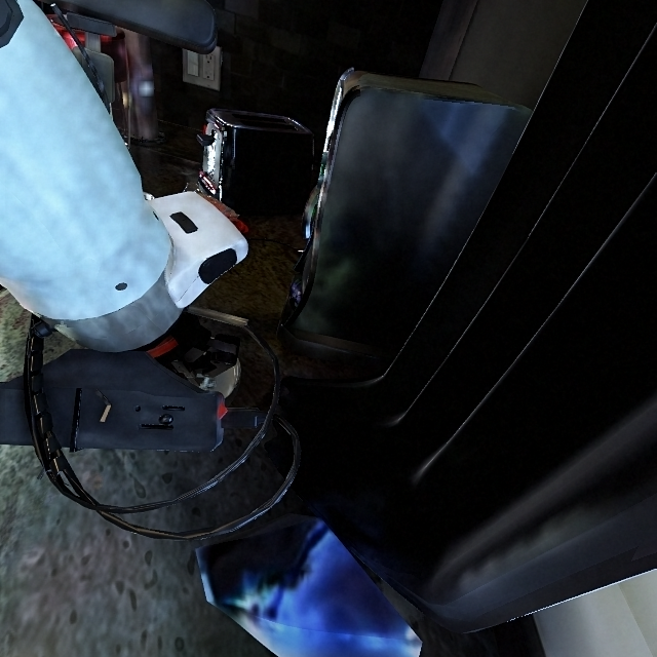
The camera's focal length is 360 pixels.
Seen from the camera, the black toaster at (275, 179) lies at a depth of 83.4 centimeters.
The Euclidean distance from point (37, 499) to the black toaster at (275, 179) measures 72.3 centimeters.
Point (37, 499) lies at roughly 33.3 centimeters from the camera.
